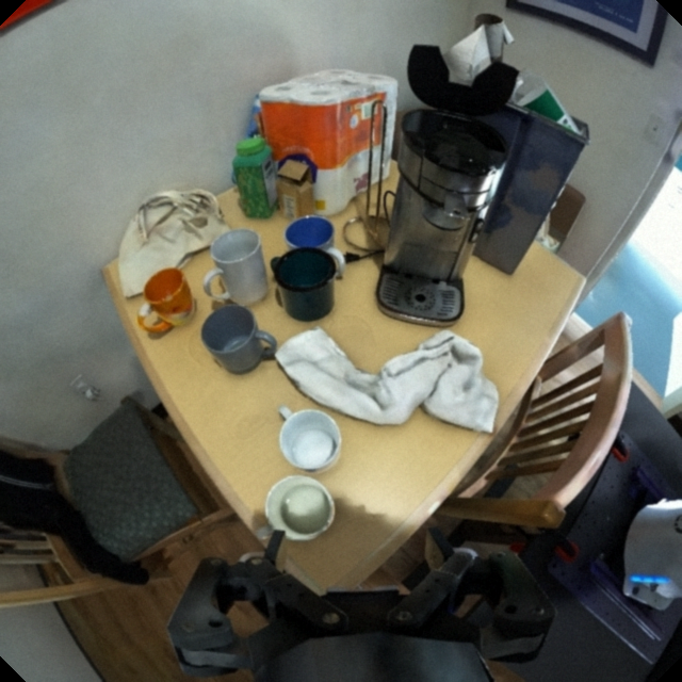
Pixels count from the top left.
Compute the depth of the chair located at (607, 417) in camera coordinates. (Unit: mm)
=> 366 mm.
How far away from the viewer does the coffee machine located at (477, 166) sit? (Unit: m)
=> 0.305 m.
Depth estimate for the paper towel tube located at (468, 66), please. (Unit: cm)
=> 30.0 cm.
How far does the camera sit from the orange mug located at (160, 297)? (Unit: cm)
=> 55.3 cm.
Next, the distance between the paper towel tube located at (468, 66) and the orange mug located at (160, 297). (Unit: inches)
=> 25.8 in.
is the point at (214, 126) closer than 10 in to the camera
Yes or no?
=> No.
